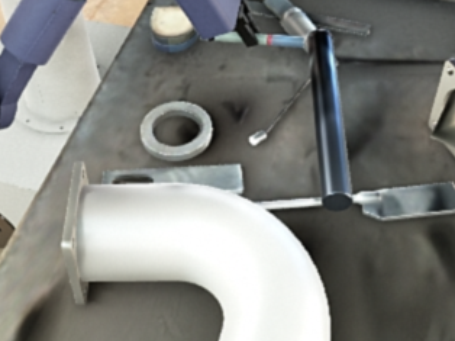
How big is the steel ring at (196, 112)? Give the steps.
Real span ~ 8.7 cm
Edges: (140, 131), (211, 131)
Apparent span = 211 - 140 = 71 px
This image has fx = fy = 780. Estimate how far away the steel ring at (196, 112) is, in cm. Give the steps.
Depth = focal length * real span / apparent span = 780 * 8.7 / 71 = 95.6 cm
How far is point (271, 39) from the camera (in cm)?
100.4
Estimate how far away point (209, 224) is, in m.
0.747
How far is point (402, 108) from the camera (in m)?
0.963
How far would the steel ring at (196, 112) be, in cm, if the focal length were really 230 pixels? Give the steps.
Depth = focal length * real span / apparent span = 230 * 8.7 / 71 = 28.2 cm
